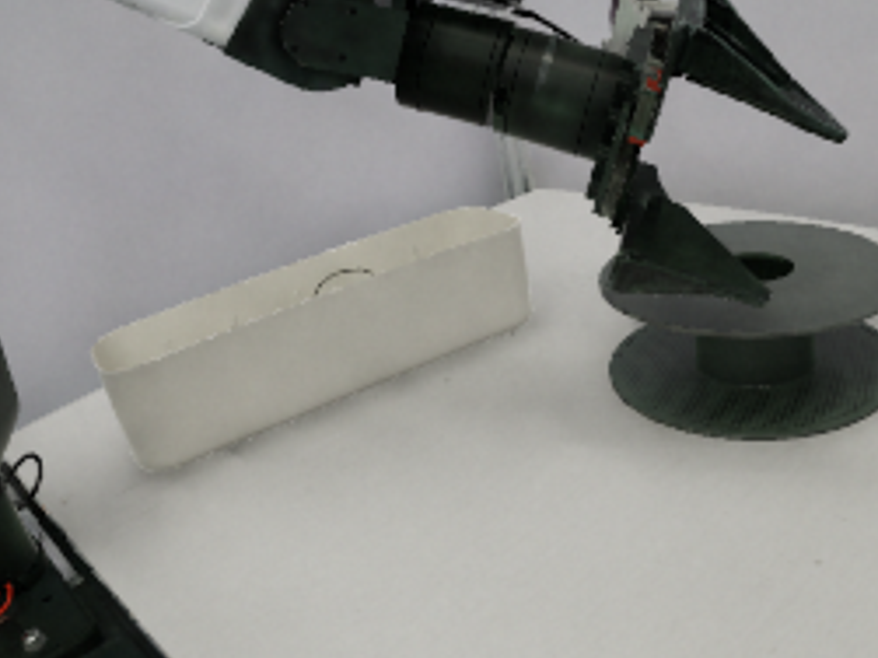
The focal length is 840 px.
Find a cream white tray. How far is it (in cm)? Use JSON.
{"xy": [176, 372], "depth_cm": 54.1}
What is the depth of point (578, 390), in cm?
53.7
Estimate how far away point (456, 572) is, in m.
0.405
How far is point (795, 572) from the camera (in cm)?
34.1
